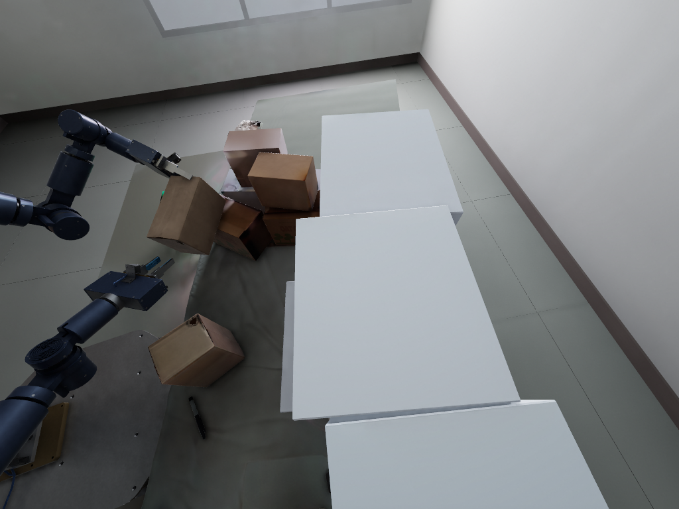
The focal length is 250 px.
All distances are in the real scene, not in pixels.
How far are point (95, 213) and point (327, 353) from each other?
237.8 centimetres

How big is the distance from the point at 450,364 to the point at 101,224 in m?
2.401

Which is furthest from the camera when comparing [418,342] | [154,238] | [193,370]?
[154,238]

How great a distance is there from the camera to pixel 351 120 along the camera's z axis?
27.37 inches

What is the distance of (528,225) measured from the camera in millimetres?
1614

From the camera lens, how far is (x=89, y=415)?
855 mm

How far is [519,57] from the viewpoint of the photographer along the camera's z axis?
4.930ft

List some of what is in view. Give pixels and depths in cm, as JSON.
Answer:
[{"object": "small brown cardboard box", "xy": [209, 341], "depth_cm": 64.3}, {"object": "brown carton", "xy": [293, 190], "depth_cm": 80.6}, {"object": "white carton", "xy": [431, 342], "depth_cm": 36.8}]

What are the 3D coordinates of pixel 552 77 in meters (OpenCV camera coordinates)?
(1.133, -0.942, 1.330)

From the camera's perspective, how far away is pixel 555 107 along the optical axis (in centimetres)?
134.2

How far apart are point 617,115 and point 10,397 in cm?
208.5

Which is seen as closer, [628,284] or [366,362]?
[366,362]

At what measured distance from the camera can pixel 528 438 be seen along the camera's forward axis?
30.7 centimetres

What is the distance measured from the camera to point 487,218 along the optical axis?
1.656m

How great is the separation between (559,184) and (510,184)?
0.353m

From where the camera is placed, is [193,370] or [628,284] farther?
[628,284]

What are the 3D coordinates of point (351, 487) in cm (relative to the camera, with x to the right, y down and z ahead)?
(1.4, 27.3, 29.3)

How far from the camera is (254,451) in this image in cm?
69.5
